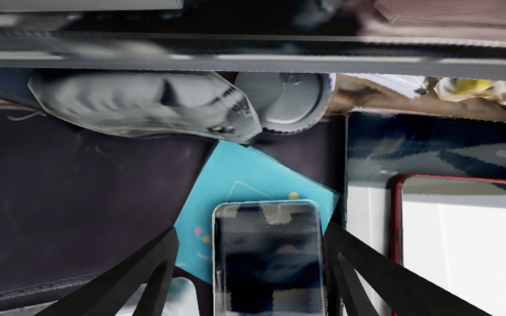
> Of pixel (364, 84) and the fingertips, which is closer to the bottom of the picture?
The fingertips are nearer the bottom of the picture than pixel (364, 84).
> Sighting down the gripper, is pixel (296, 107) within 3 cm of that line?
no
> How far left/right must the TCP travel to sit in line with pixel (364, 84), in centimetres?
The lateral move that lines the hand up with pixel (364, 84) is 8.4 cm to the right.
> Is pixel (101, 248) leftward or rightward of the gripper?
Pixel (101, 248) is positioned to the gripper's left.
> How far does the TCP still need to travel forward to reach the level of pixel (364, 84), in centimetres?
Along where the gripper points, the separation between its tips and pixel (364, 84) is 7.1 cm.
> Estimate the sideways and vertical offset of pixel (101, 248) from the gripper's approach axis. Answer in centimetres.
To center pixel (101, 248) on the tool axis, the gripper moves 9.9 cm to the left and 2.5 cm down.
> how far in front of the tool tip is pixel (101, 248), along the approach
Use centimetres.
The approach-axis offset between the TCP and pixel (101, 248) is 1.3 cm.
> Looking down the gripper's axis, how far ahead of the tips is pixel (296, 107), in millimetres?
The axial distance from the jaws to pixel (296, 107) is 46 mm.
